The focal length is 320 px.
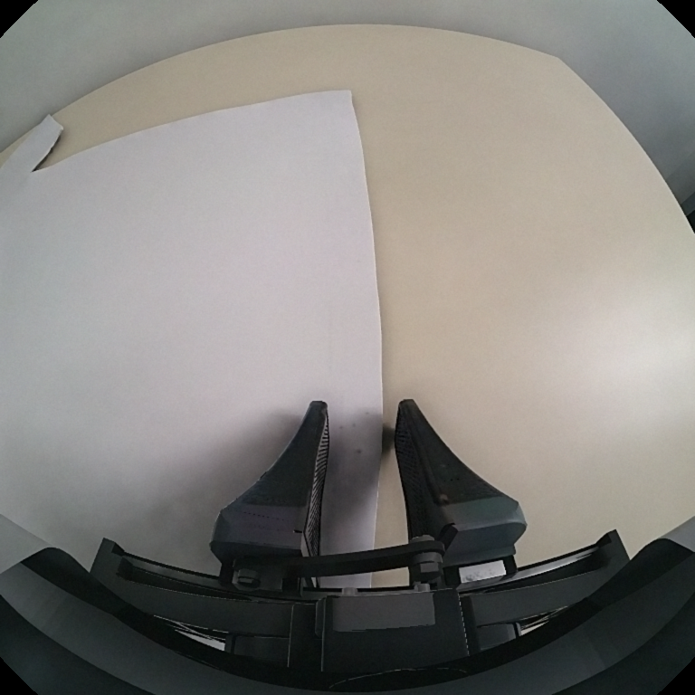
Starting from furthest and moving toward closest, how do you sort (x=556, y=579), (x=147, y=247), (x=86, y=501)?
(x=147, y=247) > (x=86, y=501) > (x=556, y=579)

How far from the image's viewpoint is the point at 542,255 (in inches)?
6.67

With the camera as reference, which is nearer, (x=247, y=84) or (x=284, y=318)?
(x=284, y=318)

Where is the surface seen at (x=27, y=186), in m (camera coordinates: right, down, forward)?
(-0.342, -0.172, 0.187)

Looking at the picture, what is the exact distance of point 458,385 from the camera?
148 millimetres

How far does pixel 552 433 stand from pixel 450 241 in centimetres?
12.1

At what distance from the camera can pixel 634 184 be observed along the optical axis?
7.89 inches

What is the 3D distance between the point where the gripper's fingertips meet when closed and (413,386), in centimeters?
3.1

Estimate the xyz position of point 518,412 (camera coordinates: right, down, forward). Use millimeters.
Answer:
(87, 33, 145)

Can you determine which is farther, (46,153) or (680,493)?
(46,153)

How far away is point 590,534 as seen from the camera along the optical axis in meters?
0.12

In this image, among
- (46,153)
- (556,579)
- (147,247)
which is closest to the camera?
(556,579)

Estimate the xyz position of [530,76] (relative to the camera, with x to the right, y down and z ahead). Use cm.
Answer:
(22.2, -32.9, 24.4)

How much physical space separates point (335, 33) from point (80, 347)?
419 millimetres

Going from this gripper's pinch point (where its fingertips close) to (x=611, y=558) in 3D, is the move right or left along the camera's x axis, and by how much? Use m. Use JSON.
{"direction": "right", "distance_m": 0.073}

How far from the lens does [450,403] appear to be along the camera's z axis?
14.6cm

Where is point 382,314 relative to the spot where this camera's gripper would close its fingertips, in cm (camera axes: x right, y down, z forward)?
(1.1, -4.6, 2.4)

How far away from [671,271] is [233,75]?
0.45 m

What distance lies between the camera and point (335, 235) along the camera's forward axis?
0.17 m

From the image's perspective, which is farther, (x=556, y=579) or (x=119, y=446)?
(x=119, y=446)

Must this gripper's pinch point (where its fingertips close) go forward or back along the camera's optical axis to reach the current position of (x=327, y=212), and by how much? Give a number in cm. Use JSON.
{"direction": "forward", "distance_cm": 3.8}

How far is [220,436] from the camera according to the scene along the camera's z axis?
0.455 ft

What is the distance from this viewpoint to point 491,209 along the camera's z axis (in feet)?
0.58

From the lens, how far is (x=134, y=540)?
122mm

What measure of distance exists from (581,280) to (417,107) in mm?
183

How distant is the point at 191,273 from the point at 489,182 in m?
0.20

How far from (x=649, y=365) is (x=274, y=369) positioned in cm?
24.3
